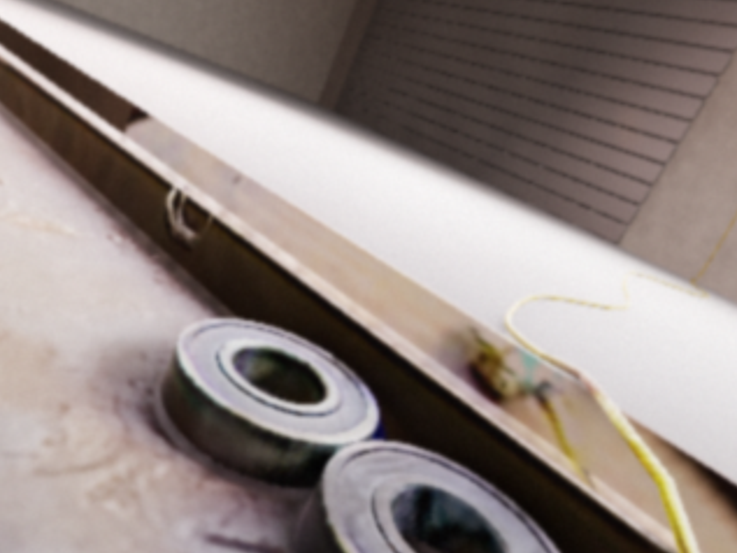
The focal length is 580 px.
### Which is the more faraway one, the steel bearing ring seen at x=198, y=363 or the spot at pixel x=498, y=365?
The spot at pixel x=498, y=365.

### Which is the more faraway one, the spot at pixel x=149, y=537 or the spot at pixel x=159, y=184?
The spot at pixel x=159, y=184.

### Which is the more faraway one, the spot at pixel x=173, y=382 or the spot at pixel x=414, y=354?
The spot at pixel x=414, y=354.

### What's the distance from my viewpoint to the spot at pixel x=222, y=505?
20.3 centimeters.

